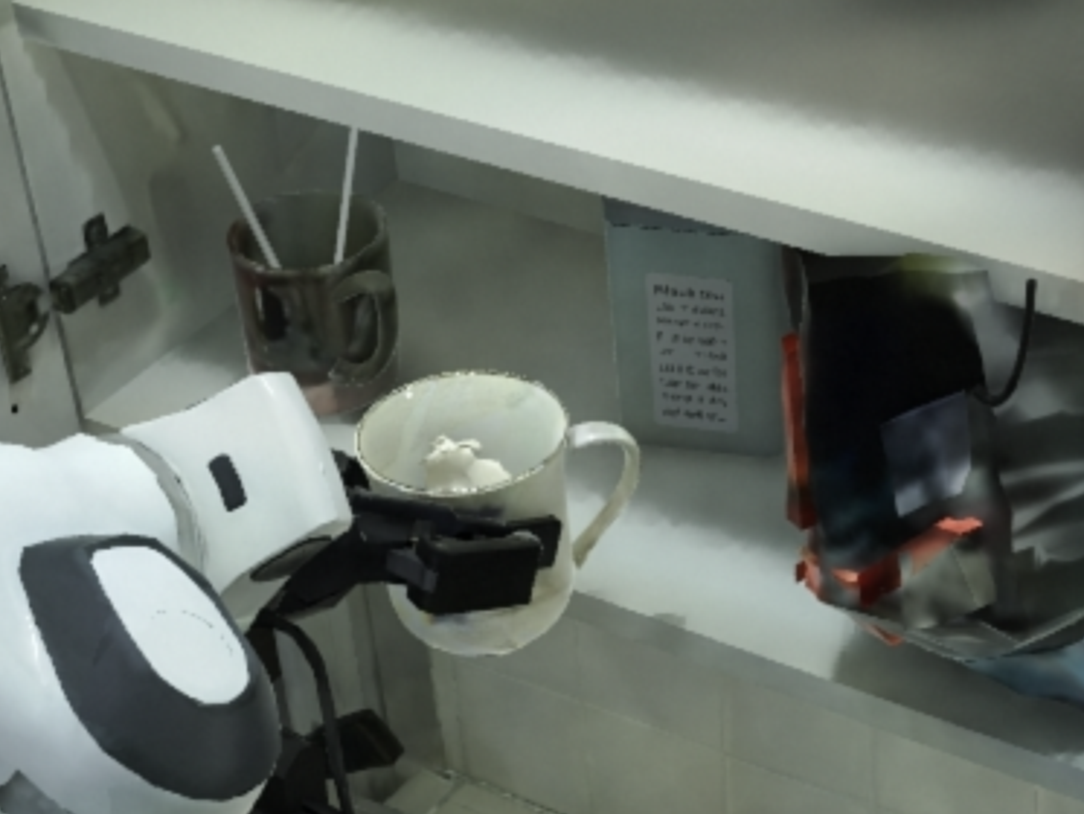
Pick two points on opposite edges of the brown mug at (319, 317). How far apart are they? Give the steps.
Real size ≈ 11.7 cm
Edges: (301, 191), (333, 415)
Size in the image = √((333 - 301)² + (415 - 191)²) = 226 px
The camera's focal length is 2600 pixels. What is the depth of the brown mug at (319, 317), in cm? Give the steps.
Distance = focal length × real size / size in the image = 2600 × 11.7 / 226 = 134.6 cm
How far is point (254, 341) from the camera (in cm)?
133.2
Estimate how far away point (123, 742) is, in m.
0.838
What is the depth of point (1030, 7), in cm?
115.3
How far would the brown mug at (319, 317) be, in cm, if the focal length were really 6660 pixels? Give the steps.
Distance = focal length × real size / size in the image = 6660 × 11.7 / 226 = 344.8 cm
